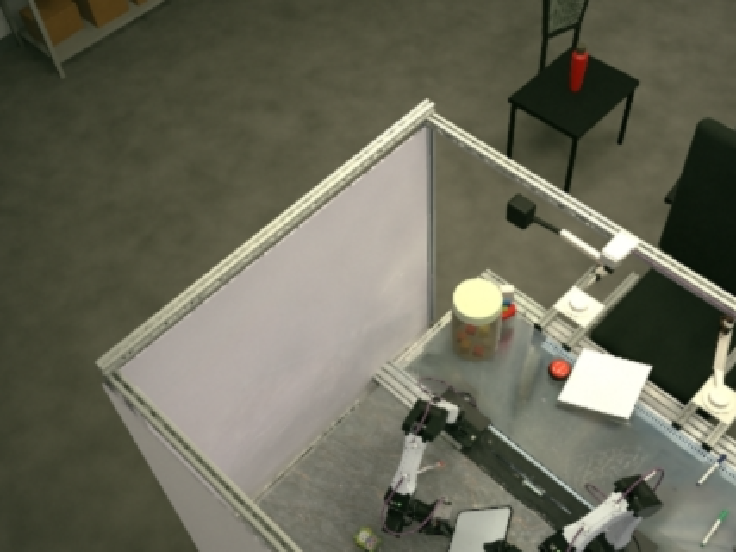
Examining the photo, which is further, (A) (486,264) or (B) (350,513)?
(A) (486,264)

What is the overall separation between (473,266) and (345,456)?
1600 mm

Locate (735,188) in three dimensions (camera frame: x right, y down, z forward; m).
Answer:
(1.243, -0.295, 3.011)

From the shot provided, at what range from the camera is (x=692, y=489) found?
8.773 feet

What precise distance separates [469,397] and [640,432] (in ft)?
1.78

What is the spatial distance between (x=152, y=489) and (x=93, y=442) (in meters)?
0.35

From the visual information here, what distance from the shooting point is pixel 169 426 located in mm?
1822

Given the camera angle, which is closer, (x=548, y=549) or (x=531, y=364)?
(x=548, y=549)

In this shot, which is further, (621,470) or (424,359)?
(424,359)

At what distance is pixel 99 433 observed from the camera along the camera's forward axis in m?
3.77

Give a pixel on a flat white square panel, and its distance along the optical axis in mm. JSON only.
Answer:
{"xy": [597, 390], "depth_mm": 2879}

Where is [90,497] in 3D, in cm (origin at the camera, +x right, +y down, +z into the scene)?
(-110.7, 88.4, 359.5)

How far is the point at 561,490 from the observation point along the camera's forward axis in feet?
8.84

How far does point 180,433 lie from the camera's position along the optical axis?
1.81 m

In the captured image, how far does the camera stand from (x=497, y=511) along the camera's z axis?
2.54 m

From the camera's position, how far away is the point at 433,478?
2.75 meters

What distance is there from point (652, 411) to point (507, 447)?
0.48m

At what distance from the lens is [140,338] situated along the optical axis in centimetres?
191.7
